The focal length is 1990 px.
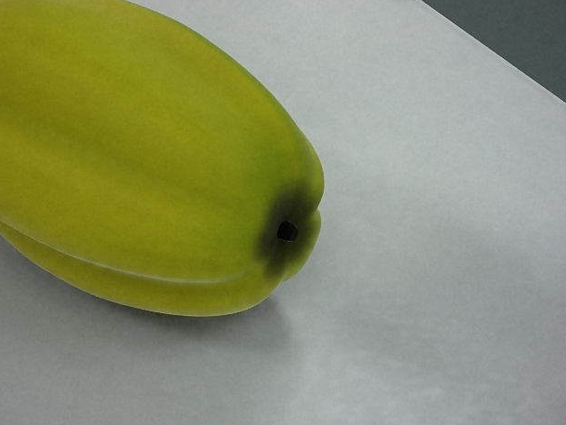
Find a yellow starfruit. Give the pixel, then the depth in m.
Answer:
[134, 101], 0.409 m

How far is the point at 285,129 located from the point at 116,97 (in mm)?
36

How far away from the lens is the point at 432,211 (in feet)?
1.60

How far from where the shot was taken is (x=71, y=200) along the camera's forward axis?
0.41 m

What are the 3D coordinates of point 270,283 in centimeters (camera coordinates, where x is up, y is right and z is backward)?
(-1.5, -0.3, -42.7)

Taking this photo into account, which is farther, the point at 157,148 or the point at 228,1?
the point at 228,1

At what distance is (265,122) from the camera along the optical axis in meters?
0.41

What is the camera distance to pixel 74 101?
1.355 feet

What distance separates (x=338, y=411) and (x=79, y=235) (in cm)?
6.8

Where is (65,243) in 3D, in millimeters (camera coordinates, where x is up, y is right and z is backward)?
(-6, -46, -421)

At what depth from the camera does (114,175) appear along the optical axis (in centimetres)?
41.1

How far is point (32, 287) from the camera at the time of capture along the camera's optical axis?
1.508ft

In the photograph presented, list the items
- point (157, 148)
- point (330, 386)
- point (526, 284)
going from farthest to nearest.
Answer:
point (526, 284)
point (330, 386)
point (157, 148)

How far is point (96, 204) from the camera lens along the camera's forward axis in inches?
16.20

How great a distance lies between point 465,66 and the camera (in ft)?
1.78

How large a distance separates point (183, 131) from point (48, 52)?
0.116 feet

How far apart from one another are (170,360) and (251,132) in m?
0.06

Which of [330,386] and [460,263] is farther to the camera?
[460,263]
